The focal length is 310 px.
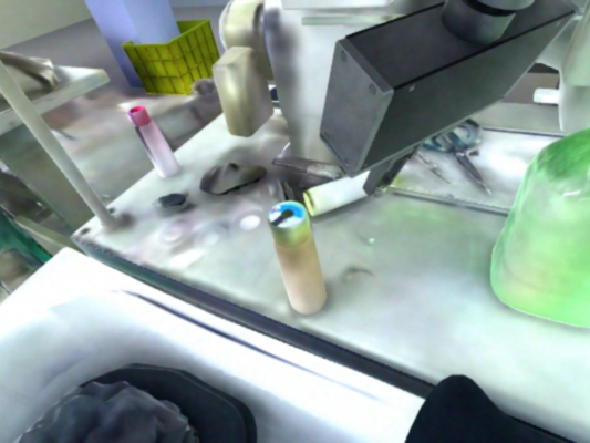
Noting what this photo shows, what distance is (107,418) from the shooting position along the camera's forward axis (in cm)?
32.4

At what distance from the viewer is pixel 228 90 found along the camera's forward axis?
40.5 cm

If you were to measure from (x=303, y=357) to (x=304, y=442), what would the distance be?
0.225 m

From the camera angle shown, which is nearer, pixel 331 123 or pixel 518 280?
pixel 331 123

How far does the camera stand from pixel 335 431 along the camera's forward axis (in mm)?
332

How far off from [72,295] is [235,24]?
388 millimetres

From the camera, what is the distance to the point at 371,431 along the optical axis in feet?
0.929

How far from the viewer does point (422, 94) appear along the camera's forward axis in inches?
6.52

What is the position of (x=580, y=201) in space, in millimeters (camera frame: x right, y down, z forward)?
(175, -13, 180)

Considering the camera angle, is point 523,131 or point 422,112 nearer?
point 422,112

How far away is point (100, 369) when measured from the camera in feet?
1.493

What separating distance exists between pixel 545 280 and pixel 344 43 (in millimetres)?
228

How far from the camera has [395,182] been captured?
0.403 meters

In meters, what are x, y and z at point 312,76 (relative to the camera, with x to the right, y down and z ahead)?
(0.024, -0.184, 0.394)

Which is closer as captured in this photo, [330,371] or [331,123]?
[331,123]

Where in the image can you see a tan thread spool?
[302,250]

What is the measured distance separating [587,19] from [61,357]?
648mm

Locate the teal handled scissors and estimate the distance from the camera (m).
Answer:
[462,156], 0.420 m

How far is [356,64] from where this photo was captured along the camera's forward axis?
0.154 meters
